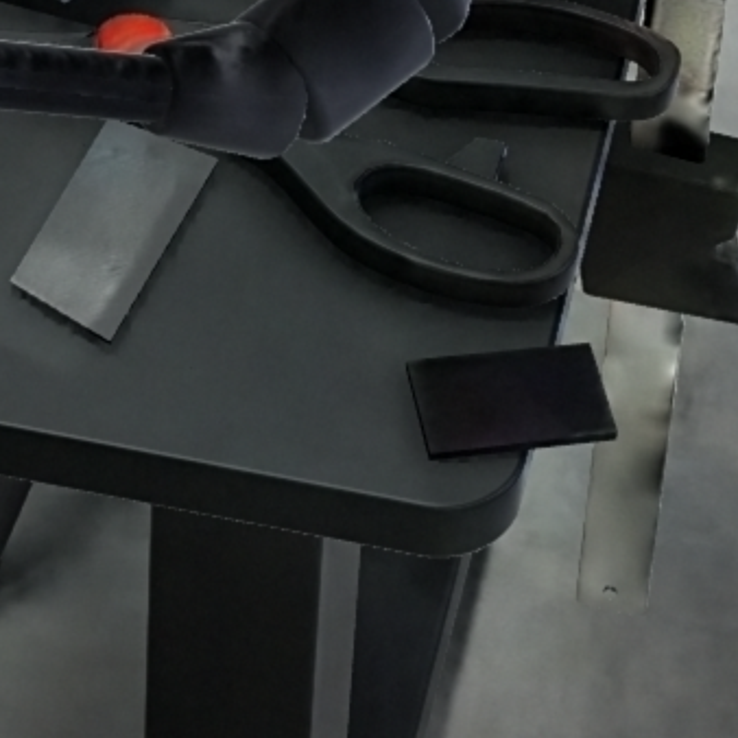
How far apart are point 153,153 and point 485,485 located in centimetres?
11.4

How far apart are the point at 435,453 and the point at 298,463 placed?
0.029 m

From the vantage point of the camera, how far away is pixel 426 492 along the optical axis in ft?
3.806

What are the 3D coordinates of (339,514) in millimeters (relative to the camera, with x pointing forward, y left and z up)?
(1164, 6, -30)

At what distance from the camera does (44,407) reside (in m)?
1.170

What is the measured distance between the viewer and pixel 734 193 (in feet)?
4.227

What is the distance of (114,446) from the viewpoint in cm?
116.4

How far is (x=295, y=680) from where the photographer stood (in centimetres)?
161.6

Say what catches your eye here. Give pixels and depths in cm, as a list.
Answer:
- scissors [332,208]: 119.7 cm

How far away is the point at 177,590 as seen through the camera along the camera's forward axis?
1597 millimetres

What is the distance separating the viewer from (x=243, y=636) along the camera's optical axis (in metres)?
1.606

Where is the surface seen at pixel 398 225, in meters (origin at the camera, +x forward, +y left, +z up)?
(1.210, -0.006, 0.031)

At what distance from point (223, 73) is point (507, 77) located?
228mm

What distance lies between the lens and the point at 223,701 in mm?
1630
